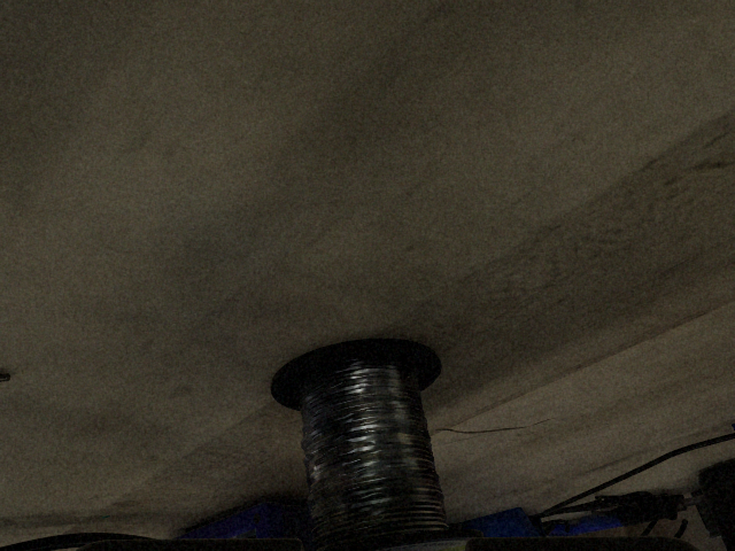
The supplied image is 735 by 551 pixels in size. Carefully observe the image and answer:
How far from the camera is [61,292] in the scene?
120mm

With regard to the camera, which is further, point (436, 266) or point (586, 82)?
point (436, 266)

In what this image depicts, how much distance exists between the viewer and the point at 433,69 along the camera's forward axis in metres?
0.09

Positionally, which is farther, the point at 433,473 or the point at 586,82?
the point at 433,473

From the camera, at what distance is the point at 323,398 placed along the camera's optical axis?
0.16m

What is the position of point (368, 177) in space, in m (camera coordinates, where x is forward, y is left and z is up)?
(0.105, 0.000, 0.018)

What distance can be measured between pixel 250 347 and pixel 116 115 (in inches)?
3.25

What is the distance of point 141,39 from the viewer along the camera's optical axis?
7.5cm

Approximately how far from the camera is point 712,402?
277 millimetres

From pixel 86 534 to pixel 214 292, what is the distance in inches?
8.47

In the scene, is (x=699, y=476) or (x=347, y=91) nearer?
(x=347, y=91)

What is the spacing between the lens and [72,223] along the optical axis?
0.10m

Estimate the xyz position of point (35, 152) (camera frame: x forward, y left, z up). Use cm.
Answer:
(8.8, 5.3, 2.0)

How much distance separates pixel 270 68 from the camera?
0.269ft

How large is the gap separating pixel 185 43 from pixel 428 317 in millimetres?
99

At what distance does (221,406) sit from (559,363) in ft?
0.39

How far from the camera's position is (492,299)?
15.2cm
